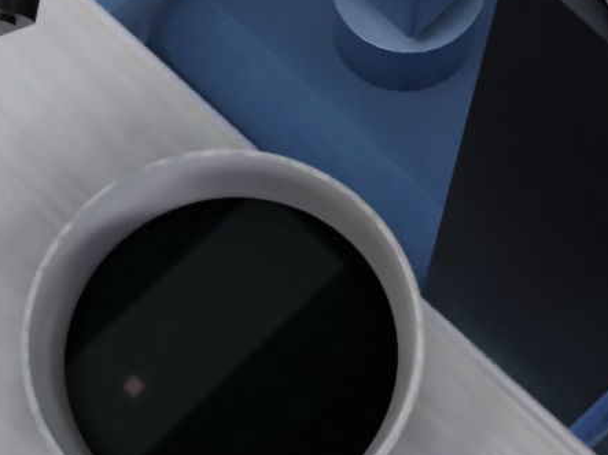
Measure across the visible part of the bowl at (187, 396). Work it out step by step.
Actual size ≈ 12.0 cm
Edge pixels: (20, 343), (425, 343)
Size in the image = 425 − 20 = 405 px
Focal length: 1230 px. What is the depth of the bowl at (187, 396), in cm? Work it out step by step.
Depth = focal length × actual size ÷ size in the image = 1230 × 12.0 ÷ 405 = 36.4 cm
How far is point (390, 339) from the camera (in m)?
0.38
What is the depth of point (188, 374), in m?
0.38
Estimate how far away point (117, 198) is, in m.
0.38
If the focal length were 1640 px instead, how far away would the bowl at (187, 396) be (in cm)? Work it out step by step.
Depth = focal length × actual size ÷ size in the image = 1640 × 12.0 ÷ 405 = 48.6 cm
